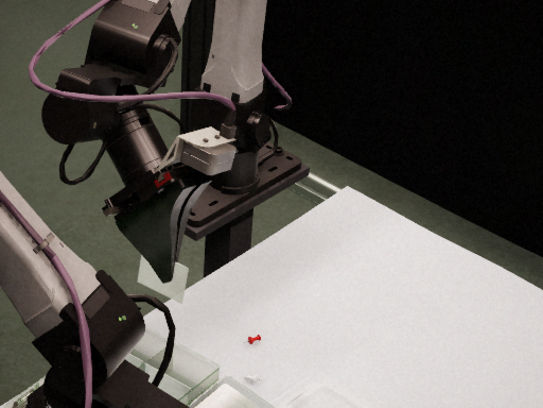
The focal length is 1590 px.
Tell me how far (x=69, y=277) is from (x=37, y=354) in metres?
1.401

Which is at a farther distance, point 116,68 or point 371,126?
point 371,126

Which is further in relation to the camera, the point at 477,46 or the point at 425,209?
the point at 425,209

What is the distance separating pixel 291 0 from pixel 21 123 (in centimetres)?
65.2

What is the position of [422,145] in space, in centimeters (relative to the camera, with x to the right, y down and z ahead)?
(27.9, -10.9, 293.0)

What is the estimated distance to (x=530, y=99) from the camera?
2.738 m

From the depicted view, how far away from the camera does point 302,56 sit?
3.047 meters

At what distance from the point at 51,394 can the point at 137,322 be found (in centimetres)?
9.9

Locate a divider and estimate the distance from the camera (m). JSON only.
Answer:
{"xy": [180, 282], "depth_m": 1.652}

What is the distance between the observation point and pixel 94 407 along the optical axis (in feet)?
4.475

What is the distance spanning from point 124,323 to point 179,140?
0.944 feet

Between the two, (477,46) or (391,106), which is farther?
(391,106)

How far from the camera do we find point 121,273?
2.874 meters

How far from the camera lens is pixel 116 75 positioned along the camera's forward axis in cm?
160.0

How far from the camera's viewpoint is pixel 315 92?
306.0 cm

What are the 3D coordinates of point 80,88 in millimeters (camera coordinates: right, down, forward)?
(-188, -113, 1556)

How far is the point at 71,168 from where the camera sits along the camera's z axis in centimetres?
314.6

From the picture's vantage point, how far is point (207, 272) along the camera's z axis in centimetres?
205.7
